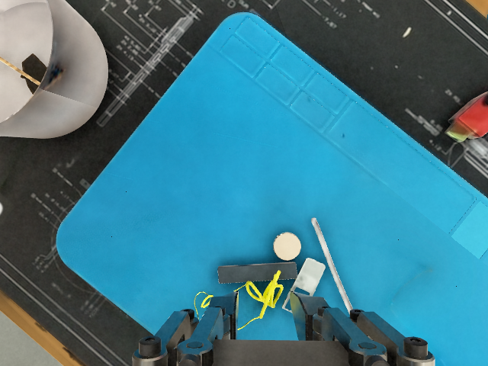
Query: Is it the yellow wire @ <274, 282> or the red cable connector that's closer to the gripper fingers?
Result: My pick is the yellow wire.
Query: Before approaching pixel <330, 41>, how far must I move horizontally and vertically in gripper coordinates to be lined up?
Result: Go 4.4 cm right and 15.9 cm up.
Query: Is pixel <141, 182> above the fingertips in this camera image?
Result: Yes.
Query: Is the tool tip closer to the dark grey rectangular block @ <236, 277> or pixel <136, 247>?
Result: Closer one's the dark grey rectangular block @ <236, 277>.
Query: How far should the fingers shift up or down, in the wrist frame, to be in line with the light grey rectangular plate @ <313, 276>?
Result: About 0.9 cm up.
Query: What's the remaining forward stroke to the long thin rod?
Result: Around 1.4 cm forward.
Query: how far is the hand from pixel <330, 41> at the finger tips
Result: It measures 16.6 cm.
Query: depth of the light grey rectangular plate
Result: Around 23.9 cm.
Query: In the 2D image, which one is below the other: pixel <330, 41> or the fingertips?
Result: In the 2D image, the fingertips are below pixel <330, 41>.
